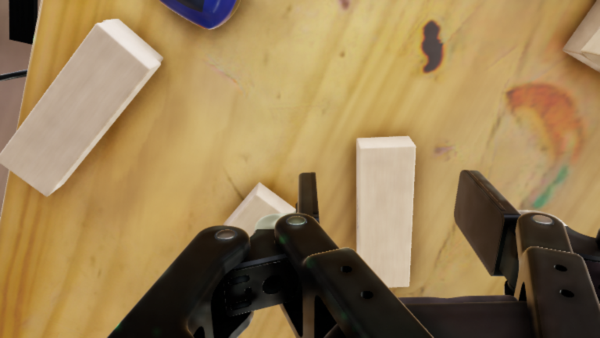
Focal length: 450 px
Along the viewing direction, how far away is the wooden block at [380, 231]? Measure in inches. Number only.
8.5
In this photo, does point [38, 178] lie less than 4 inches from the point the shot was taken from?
no
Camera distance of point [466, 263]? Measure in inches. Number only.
9.4
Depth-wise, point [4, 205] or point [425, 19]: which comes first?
point [425, 19]
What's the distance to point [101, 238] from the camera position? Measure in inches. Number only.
9.2
